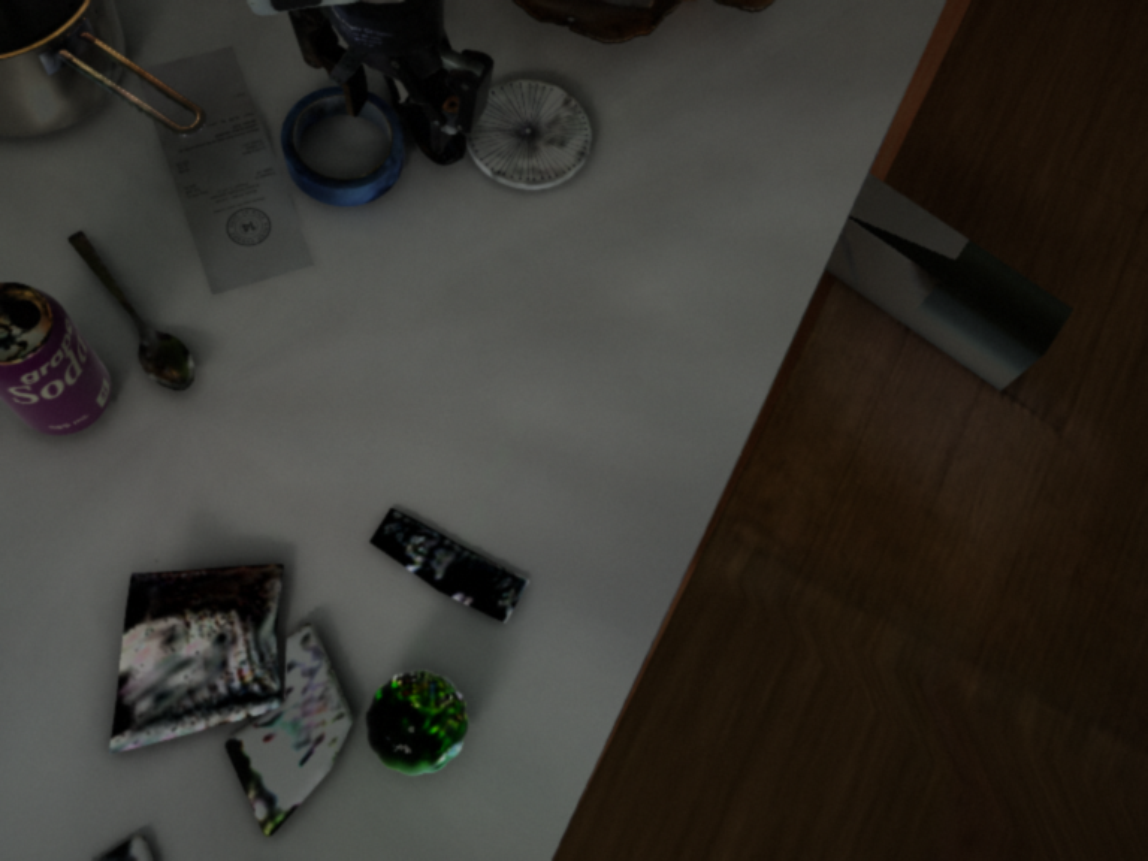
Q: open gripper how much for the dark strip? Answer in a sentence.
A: That'd be about 1.4 inches.
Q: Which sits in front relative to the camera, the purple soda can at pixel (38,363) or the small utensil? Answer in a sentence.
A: That's the purple soda can.
